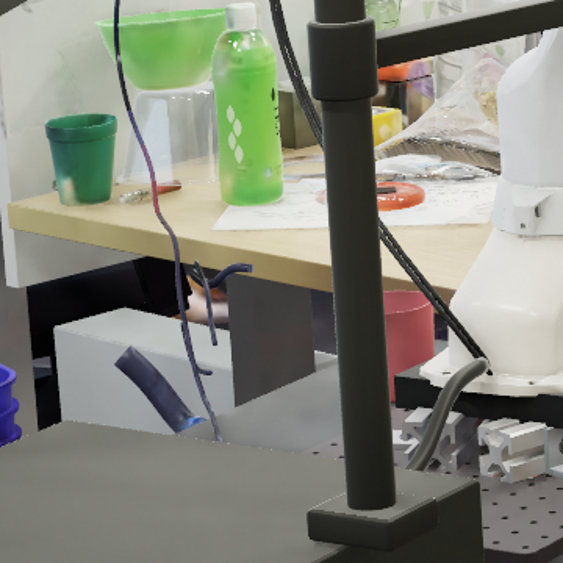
The real-world width of the green bottle is close to 0.2 feet.
The actual length of the green bottle is close to 0.7 feet.
To fit around the dark green cup at 78,168, the fingers should spread 0.2 feet.
